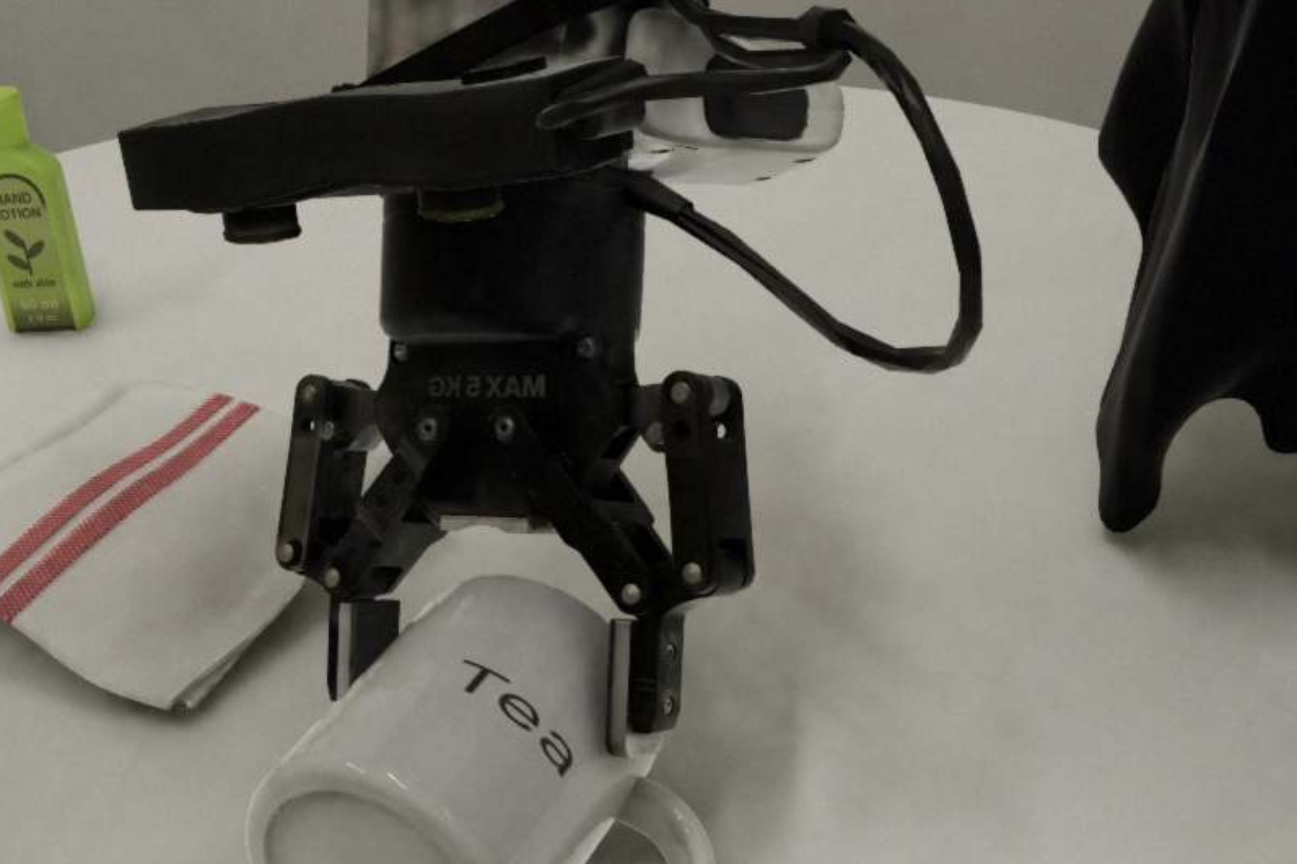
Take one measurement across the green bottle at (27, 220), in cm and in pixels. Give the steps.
Real size ≈ 9.2 cm
Endpoints: (9, 148), (55, 331)
Size in pixels = √((55 - 9)² + (331 - 148)²) = 189 px
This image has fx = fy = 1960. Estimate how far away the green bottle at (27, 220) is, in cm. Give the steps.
Depth = focal length · real size / size in pixels = 1960 · 9.2 / 189 = 95.4 cm
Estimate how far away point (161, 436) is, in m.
0.746
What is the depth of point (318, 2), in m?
1.458
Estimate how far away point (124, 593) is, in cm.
68.3
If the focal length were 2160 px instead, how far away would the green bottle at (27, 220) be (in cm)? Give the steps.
Depth = focal length · real size / size in pixels = 2160 · 9.2 / 189 = 105.1 cm
